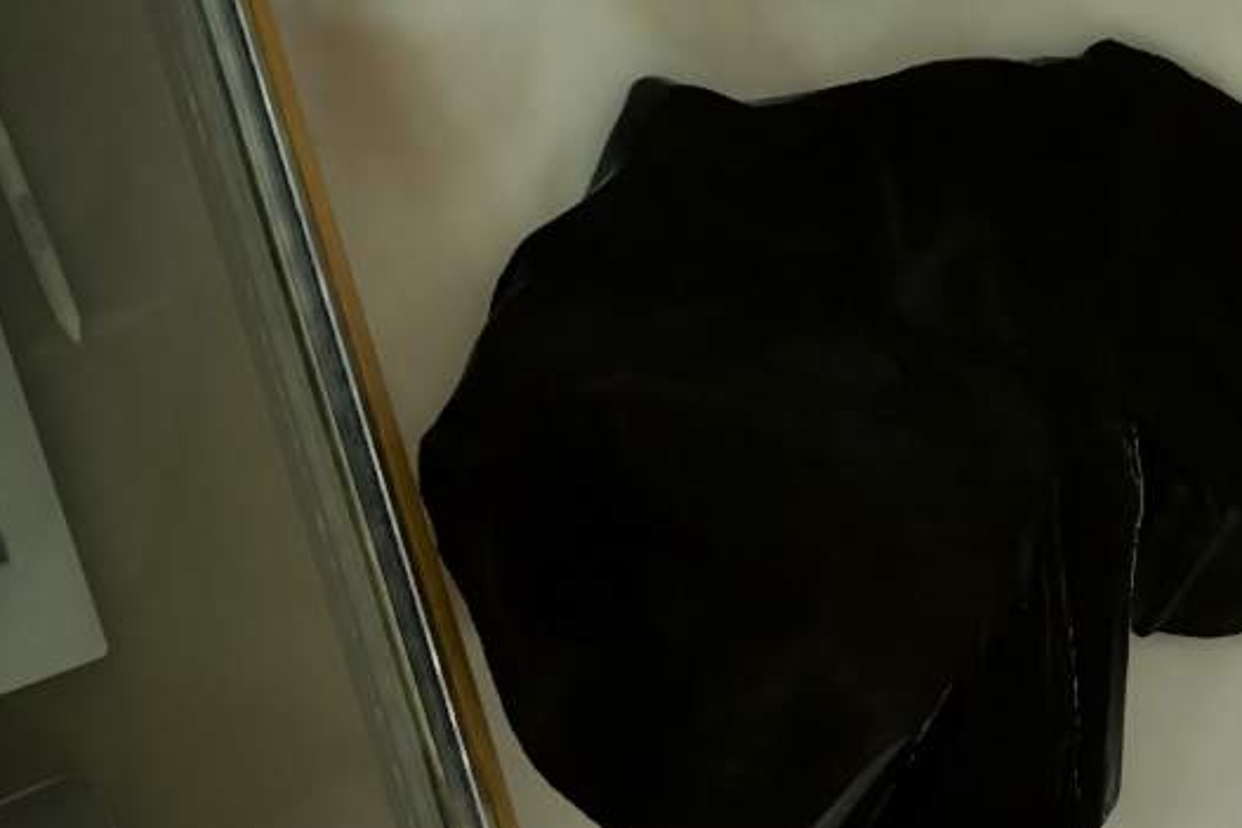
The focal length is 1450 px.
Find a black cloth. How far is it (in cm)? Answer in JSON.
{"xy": [752, 444], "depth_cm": 52.6}
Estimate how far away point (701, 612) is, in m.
0.51
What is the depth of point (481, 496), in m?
0.56
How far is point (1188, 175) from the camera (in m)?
0.61
